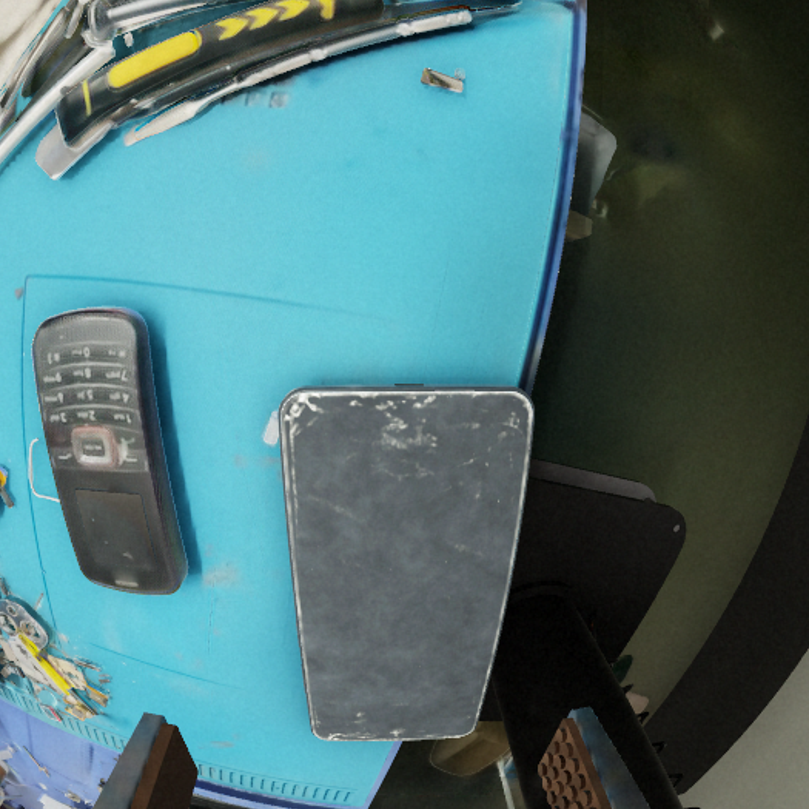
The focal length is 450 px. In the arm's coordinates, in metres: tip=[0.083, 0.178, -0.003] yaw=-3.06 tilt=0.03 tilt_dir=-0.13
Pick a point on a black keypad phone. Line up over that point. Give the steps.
Black keypad phone: pixel (110, 353)
Going straight down, the gripper lands at: (368, 570)
Offset right in the picture: about -0.077 m
Offset up in the picture: about 0.073 m
Picture right, in the arm's axes = (cos(yaw), sin(yaw)) = (cos(-3.06), sin(-3.06)) = (-0.997, -0.082)
Picture up, in the arm's axes = (-sin(yaw), cos(yaw)) = (0.082, -0.997)
Move = offset right * picture right + offset up * picture up = -0.077 * (-0.997, -0.082) + 0.073 * (0.082, -0.997) = (0.083, -0.066) m
Target = tip + move = (0.083, 0.178) + (0.083, -0.066) = (0.166, 0.112) m
Length of the move = sqrt(0.083^2 + (-0.066)^2) = 0.106 m
Lined up before moving (within 0.02 m)? 0.106 >= 0.02, so no
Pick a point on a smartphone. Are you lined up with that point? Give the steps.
Smartphone: pixel (395, 527)
Going straight down, the gripper lands at: (368, 570)
Offset right in the picture: about 0.008 m
Offset up in the picture: about 0.016 m
Picture right, in the arm's axes = (cos(yaw), sin(yaw)) = (cos(-3.06), sin(-3.06)) = (-0.997, -0.082)
Picture up, in the arm's axes = (-sin(yaw), cos(yaw)) = (0.082, -0.997)
Move = offset right * picture right + offset up * picture up = 0.008 * (-0.997, -0.082) + 0.016 * (0.082, -0.997) = (-0.007, -0.017) m
Target = tip + move = (0.083, 0.178) + (-0.007, -0.017) = (0.076, 0.161) m
Length of the move = sqrt((-0.007)^2 + (-0.017)^2) = 0.018 m
Lined up (within 0.02 m)? 0.018 < 0.02, so yes
